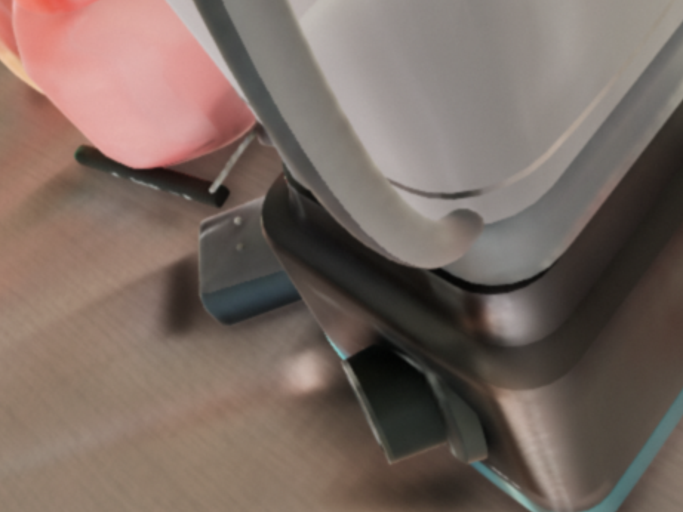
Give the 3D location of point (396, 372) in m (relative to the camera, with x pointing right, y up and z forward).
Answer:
(0.021, -0.045, 0.307)

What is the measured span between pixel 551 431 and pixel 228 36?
0.22m

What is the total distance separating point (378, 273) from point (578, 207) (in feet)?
0.26

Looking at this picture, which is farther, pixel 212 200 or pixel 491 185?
pixel 212 200

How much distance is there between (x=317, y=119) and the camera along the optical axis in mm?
103

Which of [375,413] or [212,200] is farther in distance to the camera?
[212,200]

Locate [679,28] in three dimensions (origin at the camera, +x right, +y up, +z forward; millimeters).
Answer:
(97, 65, 234)

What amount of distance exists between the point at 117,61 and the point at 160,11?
3.9 cm

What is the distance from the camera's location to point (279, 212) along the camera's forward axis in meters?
0.33

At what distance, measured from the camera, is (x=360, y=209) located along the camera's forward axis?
0.395ft

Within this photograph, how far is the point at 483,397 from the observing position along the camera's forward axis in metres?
0.27

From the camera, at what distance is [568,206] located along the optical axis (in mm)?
233

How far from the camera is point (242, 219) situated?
0.47 metres

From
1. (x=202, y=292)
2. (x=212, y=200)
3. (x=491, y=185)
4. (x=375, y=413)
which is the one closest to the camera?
(x=491, y=185)

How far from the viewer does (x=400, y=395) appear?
0.30m

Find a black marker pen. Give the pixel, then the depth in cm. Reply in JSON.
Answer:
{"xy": [157, 182], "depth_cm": 55.2}

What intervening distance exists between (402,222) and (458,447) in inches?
7.61

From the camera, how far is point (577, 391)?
26.2 centimetres
